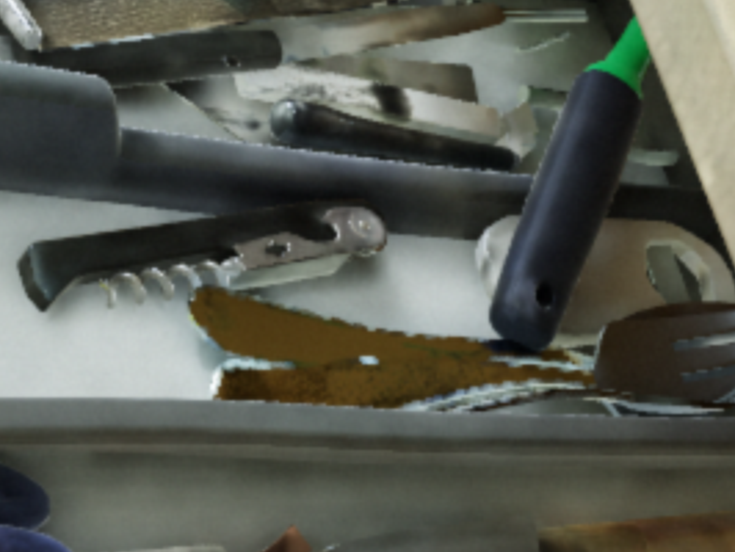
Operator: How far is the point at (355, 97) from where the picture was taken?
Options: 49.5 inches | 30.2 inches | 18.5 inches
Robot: 30.2 inches
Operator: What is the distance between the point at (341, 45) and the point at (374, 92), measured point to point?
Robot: 0.8 inches
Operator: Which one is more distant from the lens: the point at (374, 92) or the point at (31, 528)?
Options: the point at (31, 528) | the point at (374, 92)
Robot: the point at (374, 92)
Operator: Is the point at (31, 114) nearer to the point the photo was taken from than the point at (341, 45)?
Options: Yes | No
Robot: Yes
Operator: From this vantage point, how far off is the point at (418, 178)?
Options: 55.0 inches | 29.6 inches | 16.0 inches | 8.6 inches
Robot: 29.6 inches
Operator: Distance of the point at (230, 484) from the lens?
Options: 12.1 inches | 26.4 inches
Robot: 26.4 inches
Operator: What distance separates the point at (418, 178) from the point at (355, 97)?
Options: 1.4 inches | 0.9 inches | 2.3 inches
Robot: 1.4 inches
